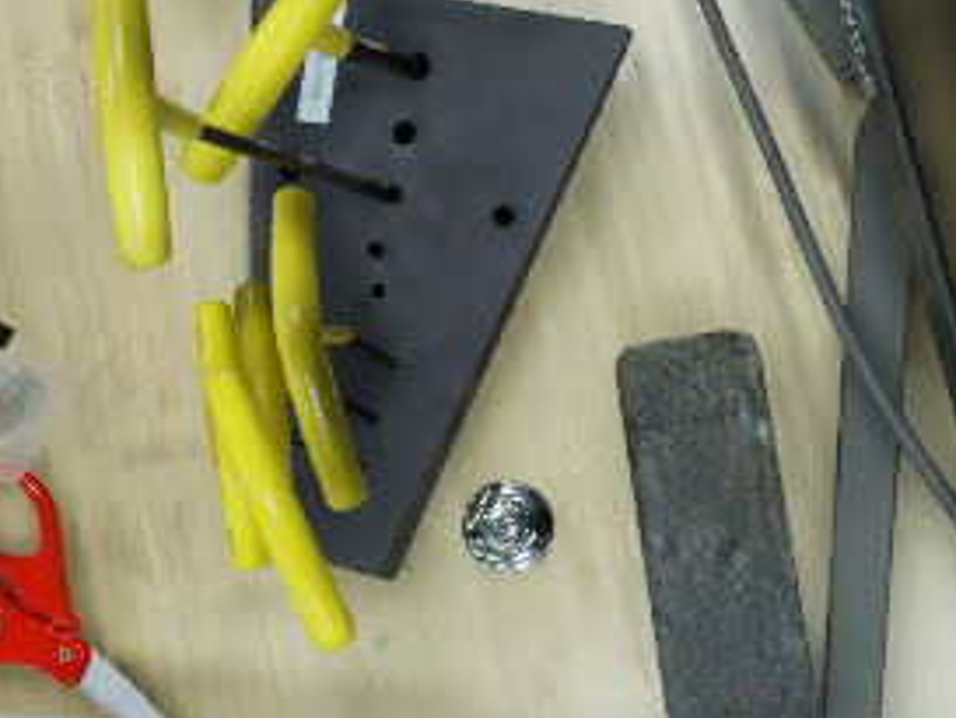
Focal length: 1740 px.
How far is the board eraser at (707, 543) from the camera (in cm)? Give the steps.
Real size ≈ 4.5 cm
Endpoints: (641, 554), (787, 530)
Size in pixels = sqrt((787 - 641)^2 + (554 - 530)^2) = 148 px
Distance from the camera = focal length * real size / size in pixels = 1740 * 4.5 / 148 = 52.9 cm
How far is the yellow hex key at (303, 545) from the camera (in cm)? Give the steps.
Real size ≈ 7.9 cm
Endpoints: (223, 368), (349, 644)
Size in pixels = sqrt((349 - 223)^2 + (644 - 368)^2) = 303 px
Distance from the camera = focal length * real size / size in pixels = 1740 * 7.9 / 303 = 45.4 cm
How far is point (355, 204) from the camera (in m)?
0.59
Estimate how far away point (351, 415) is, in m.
0.59
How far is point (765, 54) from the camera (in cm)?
58.8
